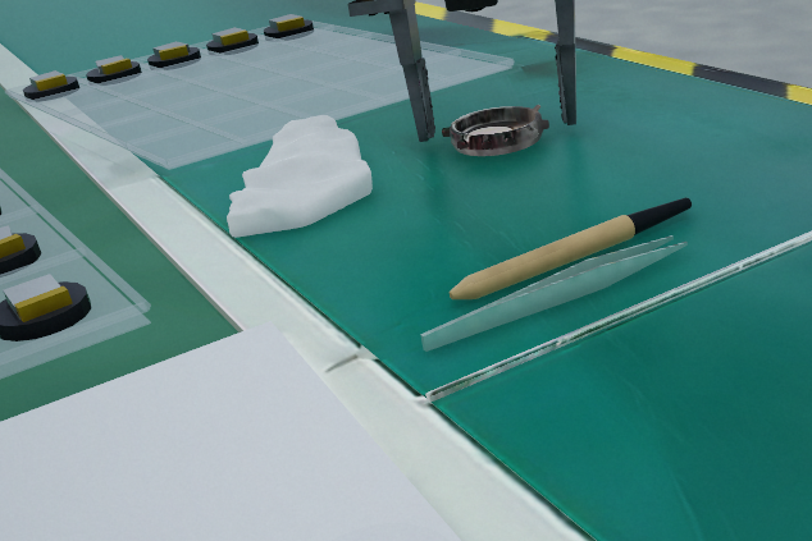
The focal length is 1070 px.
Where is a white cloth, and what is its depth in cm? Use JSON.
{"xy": [291, 179], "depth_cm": 52.4}
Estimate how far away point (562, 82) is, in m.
0.53
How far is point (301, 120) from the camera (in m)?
0.59
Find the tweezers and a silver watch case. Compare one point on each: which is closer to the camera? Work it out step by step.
Tweezers: at (576, 279), depth ≈ 38.4 cm
Silver watch case: at (475, 136), depth ≈ 53.2 cm
Comparison: 38.4 < 53.2
Closer: tweezers
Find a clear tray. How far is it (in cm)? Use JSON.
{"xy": [10, 284], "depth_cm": 48.7}
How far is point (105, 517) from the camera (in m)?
0.30
